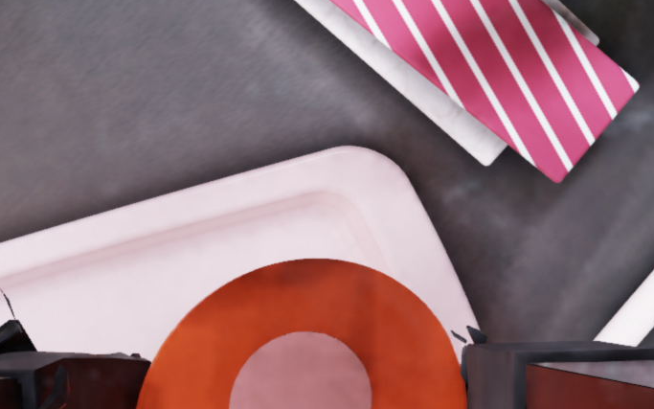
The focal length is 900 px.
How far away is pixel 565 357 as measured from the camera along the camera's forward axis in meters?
0.078

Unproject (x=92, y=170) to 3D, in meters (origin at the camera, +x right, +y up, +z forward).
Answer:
(-0.053, 0.008, 0.208)

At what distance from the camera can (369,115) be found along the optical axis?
20.5 centimetres

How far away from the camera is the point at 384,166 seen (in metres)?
0.194

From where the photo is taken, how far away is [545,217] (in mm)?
210

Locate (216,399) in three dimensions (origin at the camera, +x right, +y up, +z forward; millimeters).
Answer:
(-12, -22, 102)

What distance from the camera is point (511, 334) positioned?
0.217 metres

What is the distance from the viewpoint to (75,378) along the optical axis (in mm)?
90

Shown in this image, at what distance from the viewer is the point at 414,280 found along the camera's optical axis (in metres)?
0.201

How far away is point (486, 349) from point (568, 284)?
13.1cm

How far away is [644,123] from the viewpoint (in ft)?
0.672

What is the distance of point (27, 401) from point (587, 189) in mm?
155

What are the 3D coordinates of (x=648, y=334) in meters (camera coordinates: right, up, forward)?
(0.079, -0.032, 0.217)

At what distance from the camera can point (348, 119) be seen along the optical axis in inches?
8.07

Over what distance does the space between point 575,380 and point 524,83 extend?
0.119m
